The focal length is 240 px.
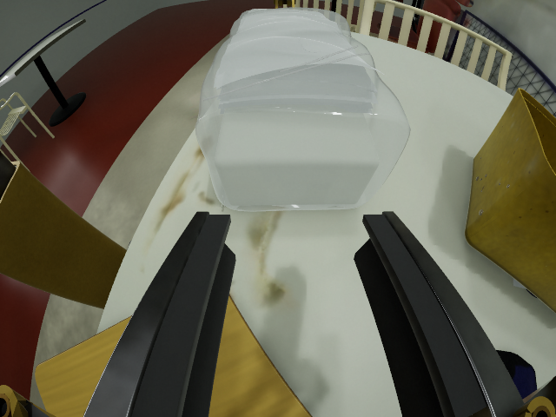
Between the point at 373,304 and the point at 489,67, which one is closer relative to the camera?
the point at 373,304

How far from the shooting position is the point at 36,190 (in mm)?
230

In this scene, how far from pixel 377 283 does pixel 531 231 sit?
142mm

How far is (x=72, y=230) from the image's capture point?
31.7cm

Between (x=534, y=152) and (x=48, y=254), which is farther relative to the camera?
(x=48, y=254)

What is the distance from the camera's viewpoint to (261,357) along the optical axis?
0.389 ft

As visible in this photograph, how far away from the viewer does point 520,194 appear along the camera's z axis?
0.093 metres

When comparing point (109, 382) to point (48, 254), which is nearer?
point (109, 382)

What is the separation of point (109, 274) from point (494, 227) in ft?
2.038

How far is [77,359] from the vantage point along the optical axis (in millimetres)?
106

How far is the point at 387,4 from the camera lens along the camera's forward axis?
449mm

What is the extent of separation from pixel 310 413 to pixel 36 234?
0.422 meters

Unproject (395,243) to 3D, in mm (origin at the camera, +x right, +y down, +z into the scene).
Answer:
(34, 10, 63)

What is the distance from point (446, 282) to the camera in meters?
0.047

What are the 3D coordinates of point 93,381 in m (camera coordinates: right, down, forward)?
(-0.129, 0.121, 0.100)

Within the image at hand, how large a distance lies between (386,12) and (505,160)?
2.083ft

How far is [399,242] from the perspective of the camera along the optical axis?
0.209 feet
